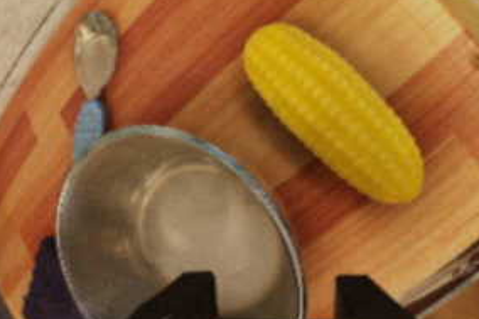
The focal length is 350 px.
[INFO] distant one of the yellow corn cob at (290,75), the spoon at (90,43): The spoon.
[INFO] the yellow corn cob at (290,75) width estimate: 31 mm.
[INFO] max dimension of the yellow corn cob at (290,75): 87 mm.
